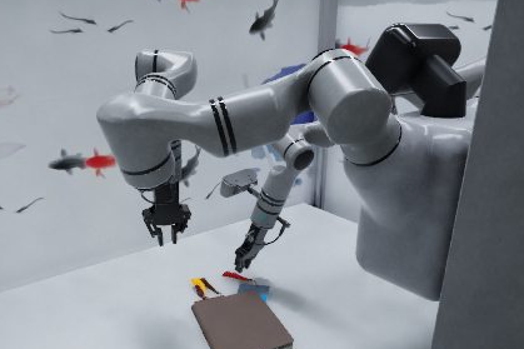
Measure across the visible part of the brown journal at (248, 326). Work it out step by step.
True size: about 15.1 cm
Opposite edges: (205, 337), (278, 319)
Size in pixels = sqrt((278 - 205)^2 + (337 - 319)^2) = 75 px
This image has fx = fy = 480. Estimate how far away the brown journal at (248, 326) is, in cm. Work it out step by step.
Depth = focal length * true size / size in pixels = 480 * 15.1 / 75 = 96.6 cm
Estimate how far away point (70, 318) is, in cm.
101.9
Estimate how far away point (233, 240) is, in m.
1.37
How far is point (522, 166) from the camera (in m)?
0.56
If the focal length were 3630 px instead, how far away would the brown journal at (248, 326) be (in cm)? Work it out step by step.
Depth = focal length * true size / size in pixels = 3630 * 15.1 / 75 = 730.8 cm
